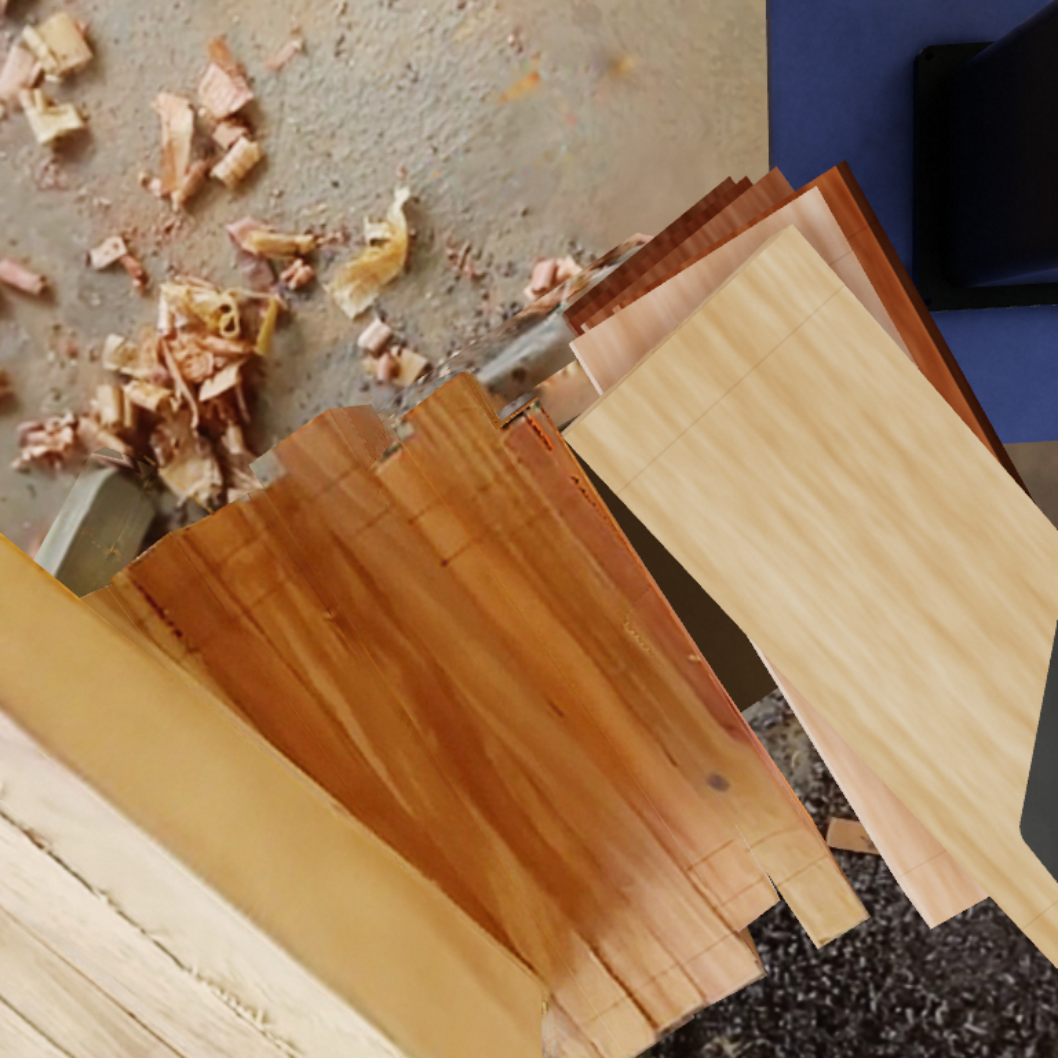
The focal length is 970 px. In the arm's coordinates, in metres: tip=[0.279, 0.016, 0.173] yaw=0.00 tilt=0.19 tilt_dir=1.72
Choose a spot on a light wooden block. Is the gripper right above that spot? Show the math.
Light wooden block: at (863, 566)
Where the gripper would land: (524, 450)
Gap right in the image ≈ 0.085 m
Gap up in the image ≈ -0.026 m
Image right, in the arm's axes = (cos(yaw), sin(yaw)) = (cos(0.00), sin(0.00)) = (1.000, 0.000)
Image up, in the arm's axes = (-sin(yaw), cos(yaw)) = (0.000, 1.000)
Move = gap right · image right + gap up · image up = 0.085 · (1.000, 0.000) + (-0.026) · (0.000, 1.000) = (0.085, -0.026) m
New position = tip + move = (0.279, 0.016) + (0.085, -0.026) = (0.364, -0.010) m
Length of the move = √(0.085² + (-0.026)²) = 0.089 m
Lined up (within 0.02 m)? 0.089 ≥ 0.02, so no
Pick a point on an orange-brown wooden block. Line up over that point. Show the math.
Orange-brown wooden block: at (324, 478)
Where the gripper would land: (524, 450)
Gap right in the image ≈ -0.064 m
Gap up in the image ≈ -0.008 m
Image right, in the arm's axes = (cos(yaw), sin(yaw)) = (cos(0.00), sin(0.00)) = (1.000, 0.000)
Image up, in the arm's axes = (-sin(yaw), cos(yaw)) = (0.000, 1.000)
Move = gap right · image right + gap up · image up = -0.064 · (1.000, 0.000) + (-0.008) · (0.000, 1.000) = (-0.064, -0.008) m
New position = tip + move = (0.279, 0.016) + (-0.064, -0.008) = (0.215, 0.008) m
Length of the move = √((-0.064)² + (-0.008)²) = 0.064 m
Lined up to begin with (within 0.02 m)? 0.064 ≥ 0.02, so no
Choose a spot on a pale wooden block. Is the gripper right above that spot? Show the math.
Pale wooden block: at (120, 948)
Where the gripper would land: (524, 450)
Gap right in the image ≈ -0.106 m
Gap up in the image ≈ -0.120 m
Image right, in the arm's axes = (cos(yaw), sin(yaw)) = (cos(0.00), sin(0.00)) = (1.000, 0.000)
Image up, in the arm's axes = (-sin(yaw), cos(yaw)) = (0.000, 1.000)
Move = gap right · image right + gap up · image up = -0.106 · (1.000, 0.000) + (-0.120) · (0.000, 1.000) = (-0.106, -0.120) m
New position = tip + move = (0.279, 0.016) + (-0.106, -0.120) = (0.173, -0.104) m
Length of the move = √((-0.106)² + (-0.120)²) = 0.160 m
Lined up (within 0.02 m)? 0.160 ≥ 0.02, so no
